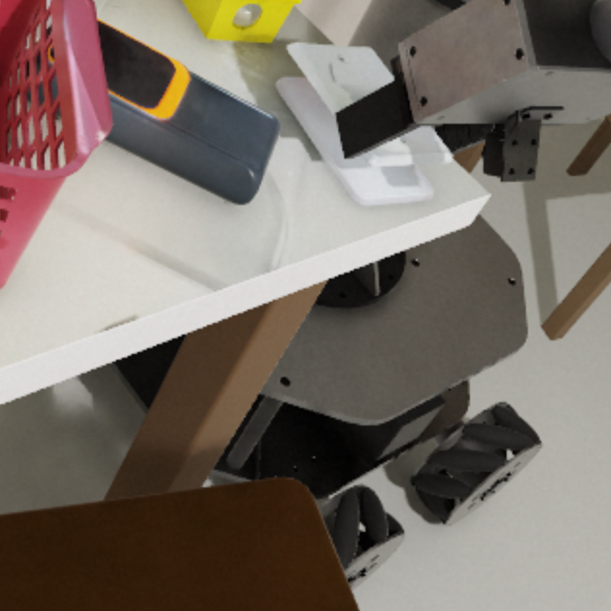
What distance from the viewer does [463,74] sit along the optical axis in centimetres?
52.7

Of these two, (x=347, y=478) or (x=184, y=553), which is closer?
(x=184, y=553)

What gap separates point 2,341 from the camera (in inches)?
19.75

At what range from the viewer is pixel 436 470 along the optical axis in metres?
1.534

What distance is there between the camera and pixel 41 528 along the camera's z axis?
2.536ft

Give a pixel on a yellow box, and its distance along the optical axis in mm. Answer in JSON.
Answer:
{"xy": [217, 8], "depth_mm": 704}

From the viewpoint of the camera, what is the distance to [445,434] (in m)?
1.485

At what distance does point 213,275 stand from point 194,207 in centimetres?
5.0

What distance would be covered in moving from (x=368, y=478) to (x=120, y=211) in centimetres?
100.6

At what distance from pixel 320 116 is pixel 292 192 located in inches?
3.06

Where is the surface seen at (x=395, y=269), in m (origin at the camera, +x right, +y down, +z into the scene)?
(0.112, -0.044, 1.339)

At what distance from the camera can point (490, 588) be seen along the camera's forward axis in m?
1.484

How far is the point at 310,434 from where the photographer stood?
1.336 meters

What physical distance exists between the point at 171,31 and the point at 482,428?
33.19 inches

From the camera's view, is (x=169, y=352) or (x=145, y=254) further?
(x=169, y=352)

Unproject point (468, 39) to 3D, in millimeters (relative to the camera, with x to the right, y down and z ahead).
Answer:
(80, -129, 521)

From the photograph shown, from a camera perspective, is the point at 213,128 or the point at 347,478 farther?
the point at 347,478

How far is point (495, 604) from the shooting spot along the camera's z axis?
1470mm
